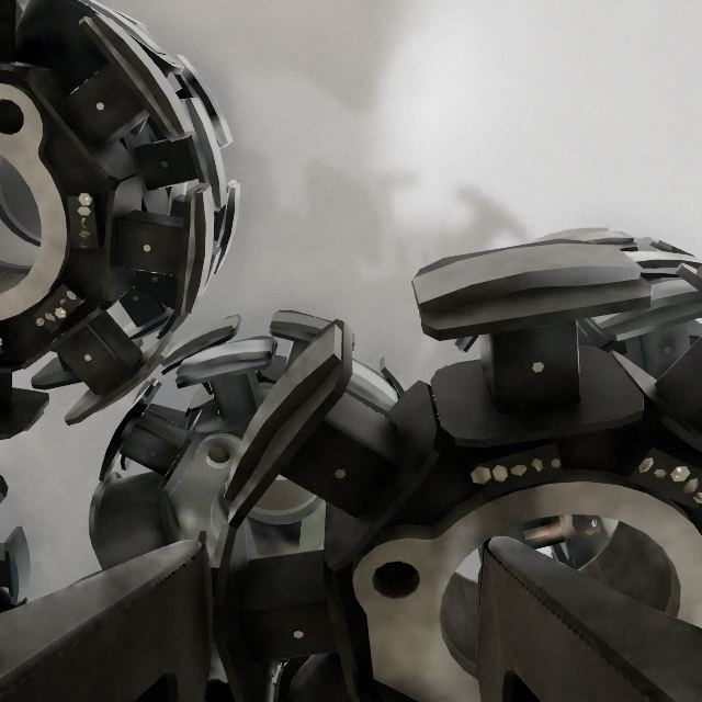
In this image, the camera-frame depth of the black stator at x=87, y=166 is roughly 4.9 inches.
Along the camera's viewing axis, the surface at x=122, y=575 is 2.8 inches out.
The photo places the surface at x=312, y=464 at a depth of 3.2 inches.
